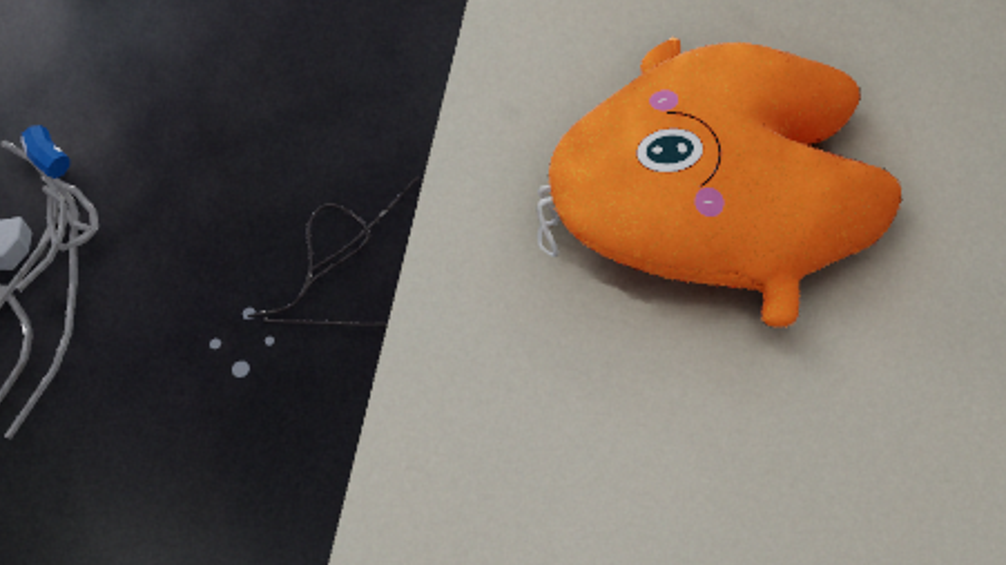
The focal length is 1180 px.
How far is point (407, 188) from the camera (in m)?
1.323
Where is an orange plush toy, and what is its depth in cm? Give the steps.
Location: (681, 137)
Endpoints: (576, 122), (889, 225)
Apparent size = sqrt((889 - 576)^2 + (225 - 122)^2) = 330 px
Physical size ≈ 10.4 cm
Depth = focal length * physical size / apparent size = 1180 * 10.4 / 330 = 37.2 cm
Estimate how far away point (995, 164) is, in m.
0.402
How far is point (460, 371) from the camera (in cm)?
37.5
